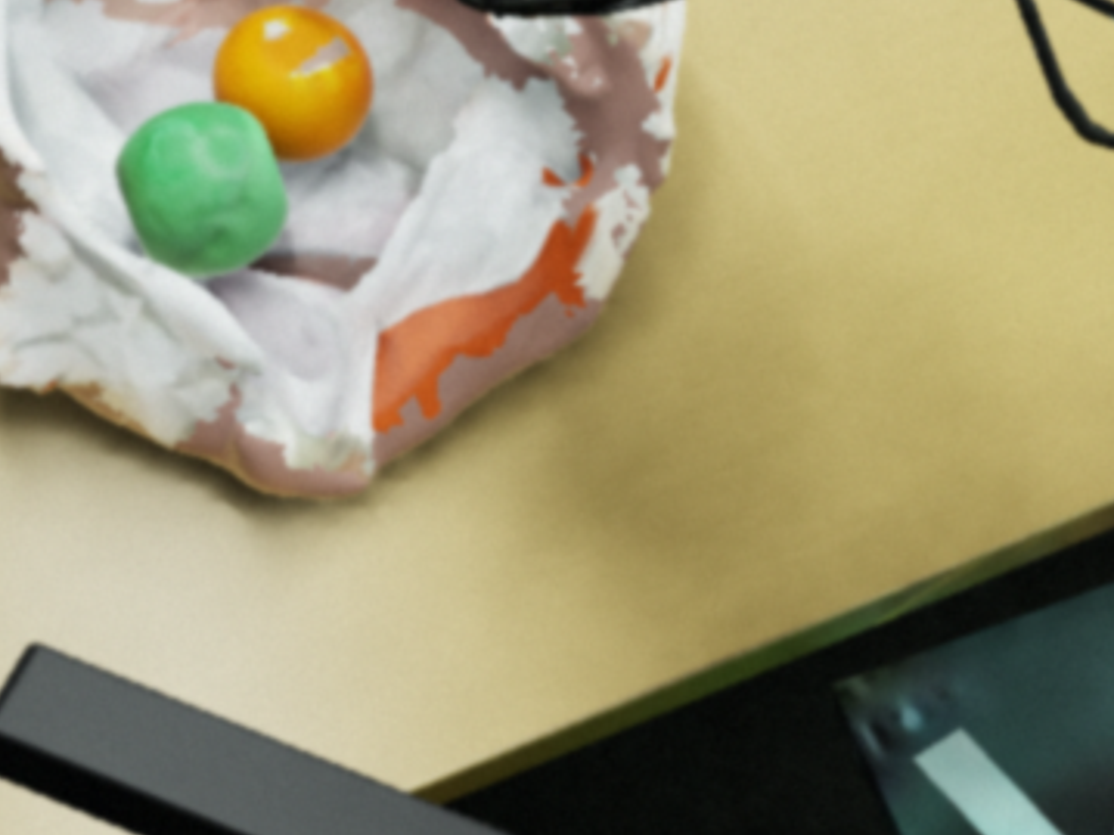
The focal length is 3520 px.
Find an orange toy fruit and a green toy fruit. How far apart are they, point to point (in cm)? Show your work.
Orange toy fruit: pixel (311, 69), depth ≈ 156.0 cm
Green toy fruit: pixel (193, 162), depth ≈ 151.6 cm
Offset in the image plane ≈ 6.4 cm
Depth offset = 156.0 - 151.6 = 4.4 cm
Total distance = √(offset in the image plane² + depth offset²) = √(6.4² + 4.4²) = 7.8 cm
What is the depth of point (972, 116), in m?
1.629
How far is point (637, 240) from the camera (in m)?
1.593
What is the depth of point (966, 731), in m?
1.555
